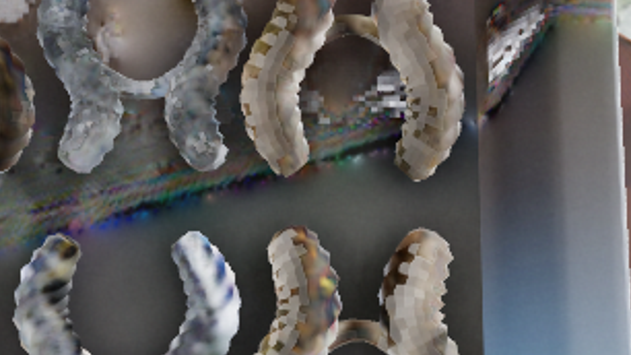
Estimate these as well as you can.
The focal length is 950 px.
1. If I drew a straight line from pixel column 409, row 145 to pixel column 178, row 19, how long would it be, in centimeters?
I'd say 6cm.
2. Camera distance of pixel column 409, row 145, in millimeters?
I'd estimate 202mm.
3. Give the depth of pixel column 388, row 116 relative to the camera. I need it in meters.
Pixel column 388, row 116 sits about 0.21m away.
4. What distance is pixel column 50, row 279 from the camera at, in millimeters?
I'd estimate 200mm.
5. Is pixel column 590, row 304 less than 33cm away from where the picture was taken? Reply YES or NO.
YES
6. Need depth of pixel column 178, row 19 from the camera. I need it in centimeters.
Close to 22cm.
